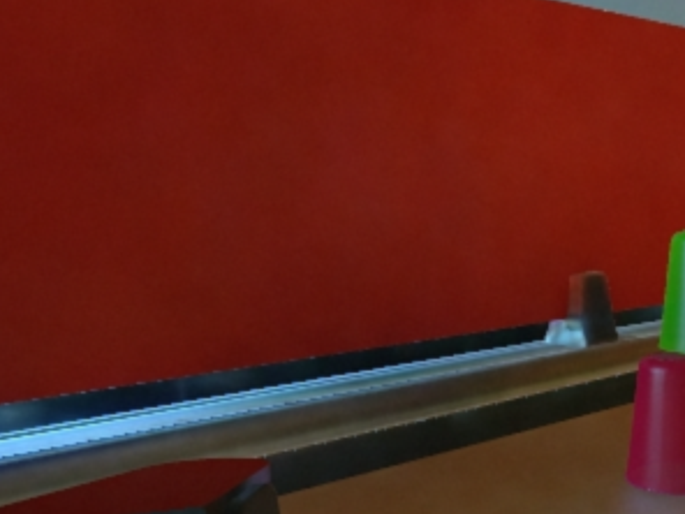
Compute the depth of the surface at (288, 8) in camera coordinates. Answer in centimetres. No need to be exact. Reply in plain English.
In this image, the depth of the surface at (288, 8) is roughly 72 centimetres.
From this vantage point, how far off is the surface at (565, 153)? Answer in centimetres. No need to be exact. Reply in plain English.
Measured from the camera, the surface at (565, 153) is 90 centimetres away.
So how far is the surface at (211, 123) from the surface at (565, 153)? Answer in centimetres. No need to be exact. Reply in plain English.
Between the surface at (211, 123) and the surface at (565, 153), the distance is 37 centimetres.
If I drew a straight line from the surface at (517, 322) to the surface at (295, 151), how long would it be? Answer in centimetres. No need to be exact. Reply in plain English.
The actual distance between the surface at (517, 322) and the surface at (295, 151) is close to 28 centimetres.
